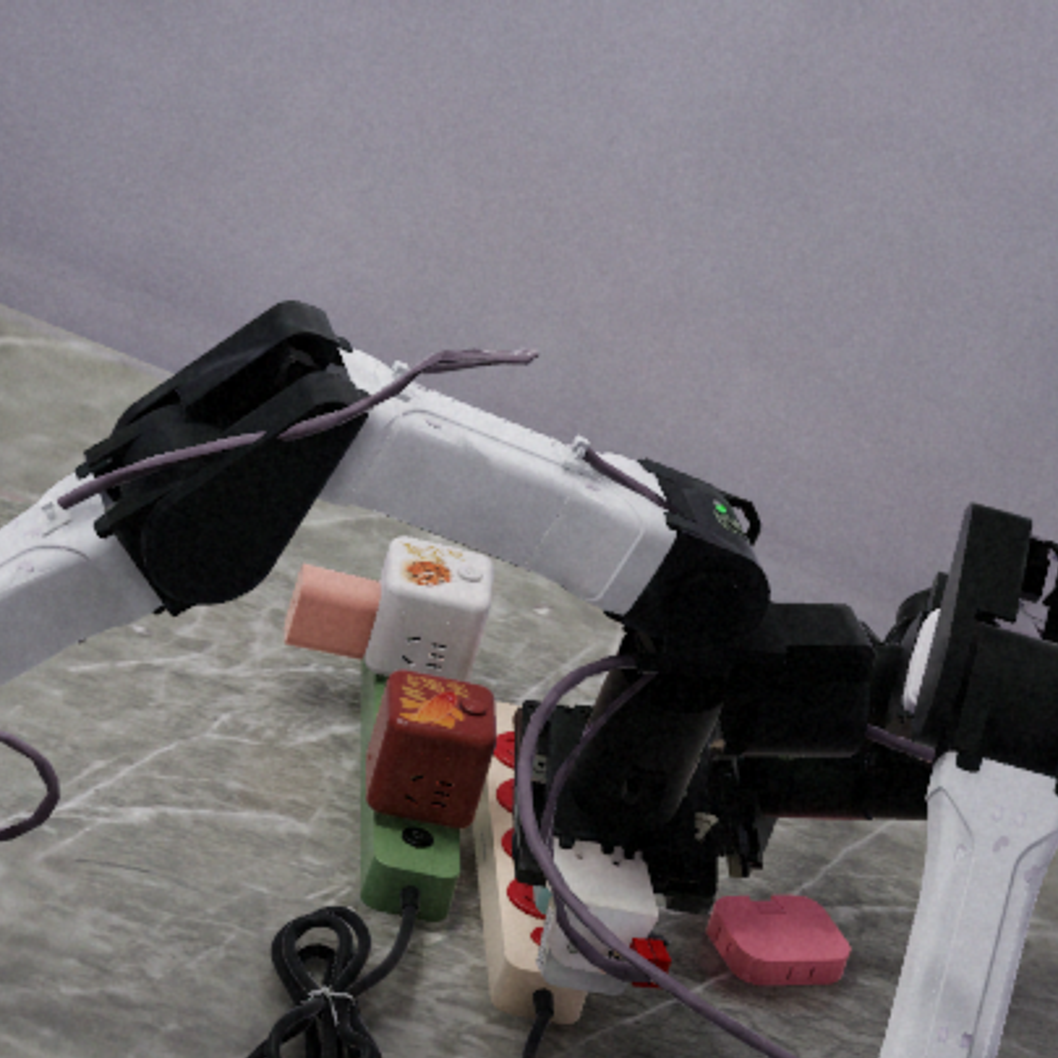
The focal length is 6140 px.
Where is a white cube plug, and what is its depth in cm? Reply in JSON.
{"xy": [421, 596], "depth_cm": 323.8}
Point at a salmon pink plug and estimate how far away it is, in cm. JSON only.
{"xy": [333, 602], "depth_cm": 325.0}
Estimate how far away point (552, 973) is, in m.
2.96
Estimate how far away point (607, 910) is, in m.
2.95
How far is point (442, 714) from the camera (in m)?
3.13
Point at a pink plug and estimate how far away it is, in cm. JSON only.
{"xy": [790, 923], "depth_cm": 318.8}
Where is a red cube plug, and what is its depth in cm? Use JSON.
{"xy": [445, 732], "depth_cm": 312.3}
